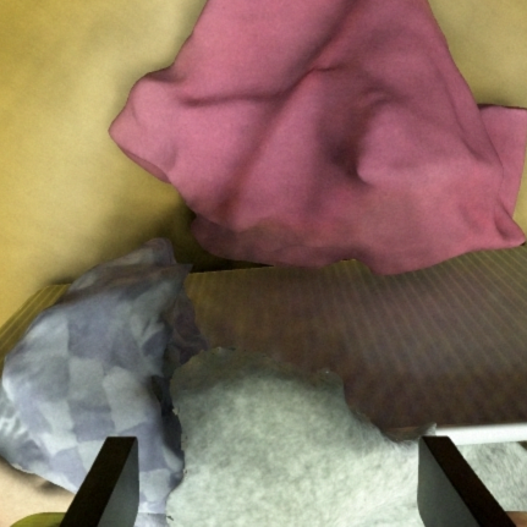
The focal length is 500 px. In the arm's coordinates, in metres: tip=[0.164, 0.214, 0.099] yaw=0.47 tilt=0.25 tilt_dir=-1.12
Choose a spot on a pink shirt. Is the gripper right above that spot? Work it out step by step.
Pink shirt: at (353, 115)
Where the gripper would land: (276, 430)
Offset right in the picture ≈ 0.034 m
Offset up in the picture ≈ 0.070 m
Picture right, in the arm's axes = (cos(yaw), sin(yaw)) = (cos(0.47), sin(0.47)) = (0.892, 0.453)
Picture up, in the arm's axes = (-sin(yaw), cos(yaw)) = (-0.453, 0.892)
Move = offset right · picture right + offset up · picture up = 0.034 · (0.892, 0.453) + 0.070 · (-0.453, 0.892) = (-0.001, 0.078) m
Target = tip + move = (0.164, 0.214) + (-0.001, 0.078) = (0.163, 0.292) m
Length of the move = √((-0.001)² + 0.078²) = 0.078 m
Lined up (within 0.02 m)? 0.078 ≥ 0.02, so no
